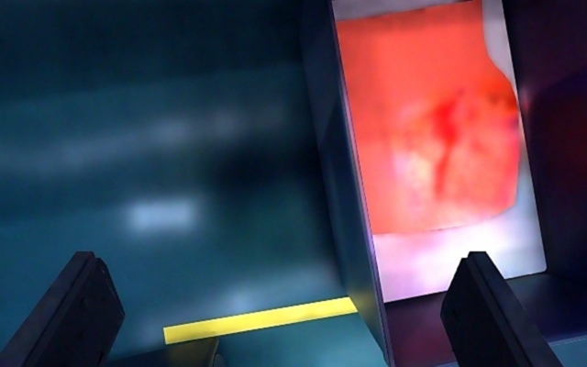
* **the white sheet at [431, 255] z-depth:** 71 centimeters.
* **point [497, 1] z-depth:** 71 centimeters.
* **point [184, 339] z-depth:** 87 centimeters.
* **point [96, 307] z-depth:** 9 centimeters.
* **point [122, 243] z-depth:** 86 centimeters.
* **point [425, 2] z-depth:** 71 centimeters.
